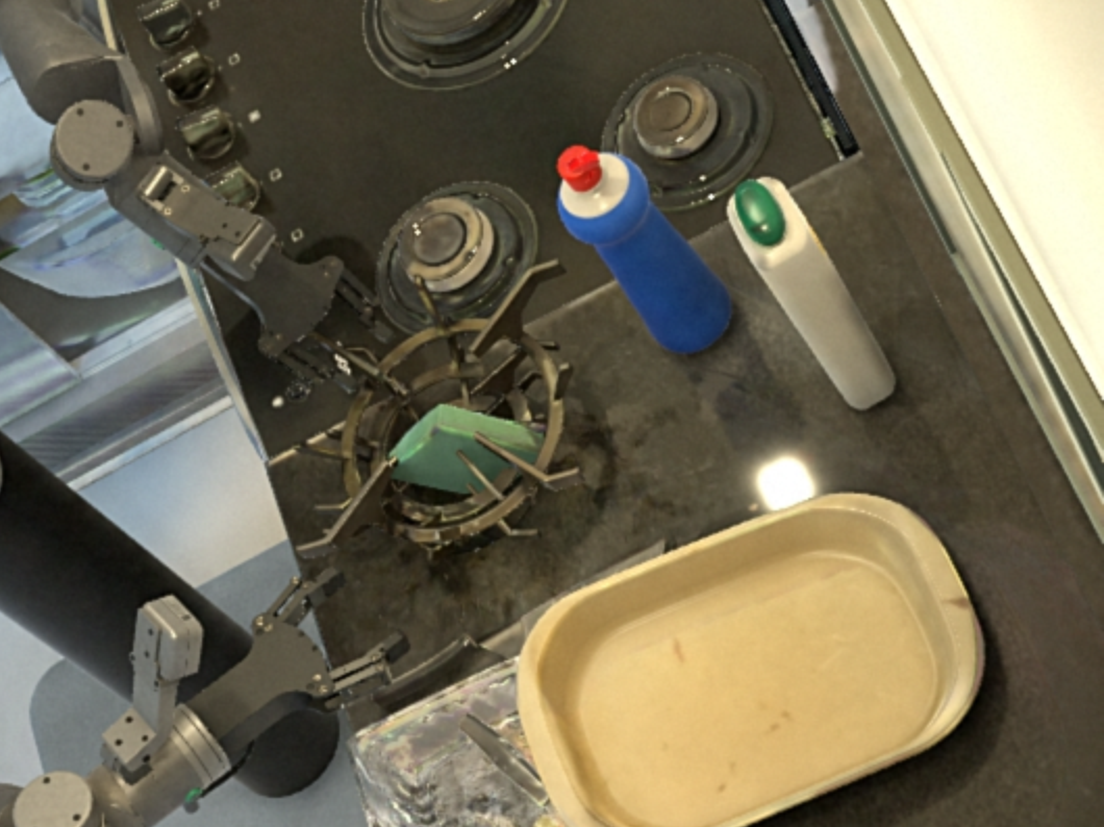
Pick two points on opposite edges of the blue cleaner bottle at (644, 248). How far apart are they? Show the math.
Physical size ≈ 5.7 cm
Edge pixels: (612, 272), (674, 227)
Apparent size = √((674 - 612)² + (272 - 227)²) = 77 px
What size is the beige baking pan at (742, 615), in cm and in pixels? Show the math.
Physical size ≈ 32.7 cm
Edge pixels: (533, 761), (962, 582)
Apparent size = √((962 - 533)² + (761 - 582)²) = 465 px
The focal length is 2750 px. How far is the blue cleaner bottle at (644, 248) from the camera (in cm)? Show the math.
Distance = focal length × physical size / apparent size = 2750 × 5.7 / 77 = 203.6 cm
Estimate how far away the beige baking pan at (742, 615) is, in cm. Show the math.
Distance = focal length × physical size / apparent size = 2750 × 32.7 / 465 = 193.4 cm
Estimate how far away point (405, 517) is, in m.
2.175
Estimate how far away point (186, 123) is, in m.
2.453
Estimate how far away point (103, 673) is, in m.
2.615
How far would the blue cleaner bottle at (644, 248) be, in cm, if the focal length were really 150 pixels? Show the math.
Distance = focal length × physical size / apparent size = 150 × 5.7 / 77 = 11.1 cm
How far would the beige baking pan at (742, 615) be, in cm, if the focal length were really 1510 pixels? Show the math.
Distance = focal length × physical size / apparent size = 1510 × 32.7 / 465 = 106.2 cm
